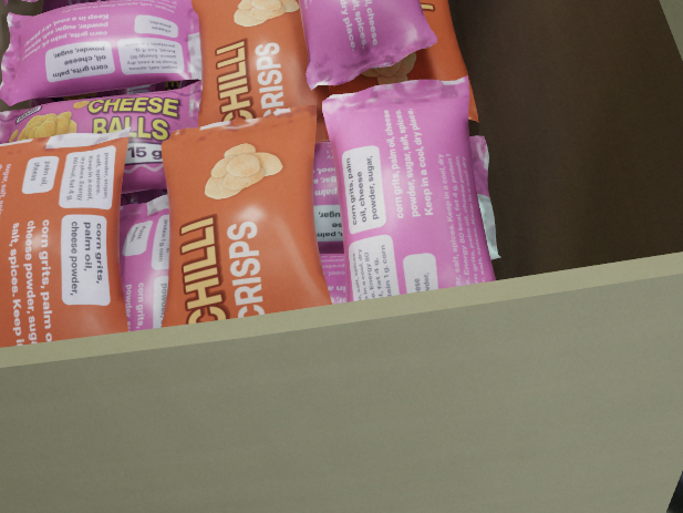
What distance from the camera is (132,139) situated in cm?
35.8

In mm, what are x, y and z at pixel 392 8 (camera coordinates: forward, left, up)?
(349, -27, 134)

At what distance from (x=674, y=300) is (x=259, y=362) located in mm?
84

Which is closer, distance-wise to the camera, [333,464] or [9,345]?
[333,464]

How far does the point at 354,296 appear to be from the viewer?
0.29 m

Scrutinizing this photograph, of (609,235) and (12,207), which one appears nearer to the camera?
(609,235)

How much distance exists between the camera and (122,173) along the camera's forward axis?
341mm

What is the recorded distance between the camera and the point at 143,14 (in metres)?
0.39

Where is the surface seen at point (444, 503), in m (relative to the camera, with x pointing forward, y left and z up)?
(0.175, -0.027, -0.067)

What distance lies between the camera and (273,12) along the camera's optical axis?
15.25 inches

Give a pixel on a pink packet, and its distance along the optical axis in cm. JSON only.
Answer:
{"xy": [381, 203], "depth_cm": 29.5}

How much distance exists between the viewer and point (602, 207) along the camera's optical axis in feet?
0.67

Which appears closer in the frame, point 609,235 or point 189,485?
point 189,485

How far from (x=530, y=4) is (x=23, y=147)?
26.5 centimetres

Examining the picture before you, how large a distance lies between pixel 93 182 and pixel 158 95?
0.08 meters

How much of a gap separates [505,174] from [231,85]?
0.539ft

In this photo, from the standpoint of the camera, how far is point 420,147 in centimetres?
30.5

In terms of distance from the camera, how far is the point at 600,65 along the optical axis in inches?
7.53
